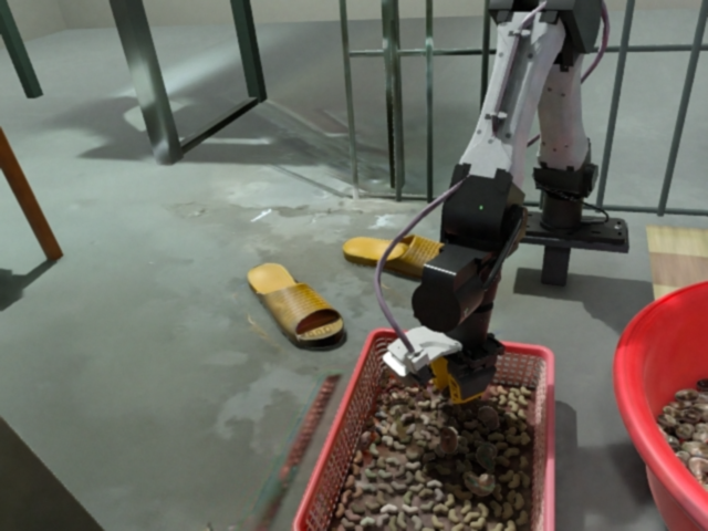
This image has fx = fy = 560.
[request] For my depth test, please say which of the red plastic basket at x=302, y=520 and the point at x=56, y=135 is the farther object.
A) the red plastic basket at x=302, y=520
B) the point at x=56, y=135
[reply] B) the point at x=56, y=135
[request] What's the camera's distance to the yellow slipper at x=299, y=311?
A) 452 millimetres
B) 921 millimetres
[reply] B) 921 millimetres
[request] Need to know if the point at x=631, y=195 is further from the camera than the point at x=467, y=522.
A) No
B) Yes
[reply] B) Yes
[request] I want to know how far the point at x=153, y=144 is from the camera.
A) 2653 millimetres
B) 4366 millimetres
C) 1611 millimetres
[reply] C) 1611 millimetres
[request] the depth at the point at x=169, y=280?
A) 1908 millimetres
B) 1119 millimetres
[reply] B) 1119 millimetres
